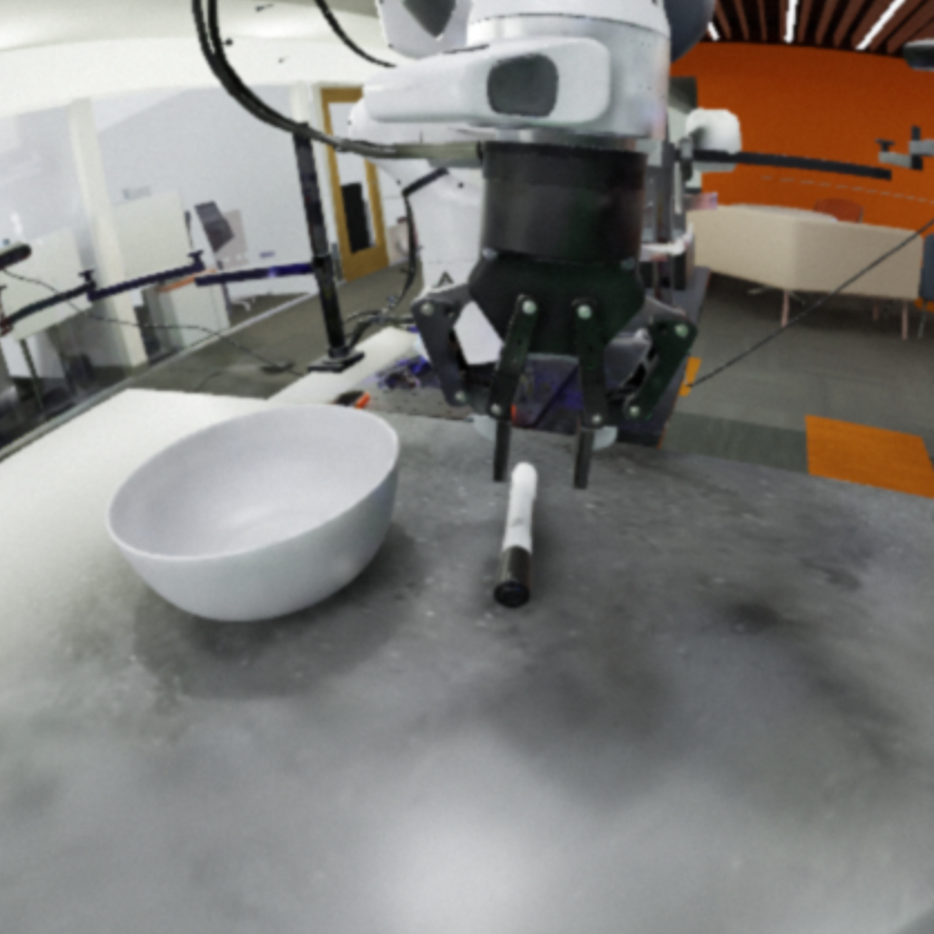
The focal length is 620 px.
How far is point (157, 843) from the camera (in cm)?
21.3
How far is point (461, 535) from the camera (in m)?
0.377
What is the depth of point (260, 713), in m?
0.272
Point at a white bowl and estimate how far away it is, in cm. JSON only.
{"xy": [318, 497], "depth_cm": 40.8}
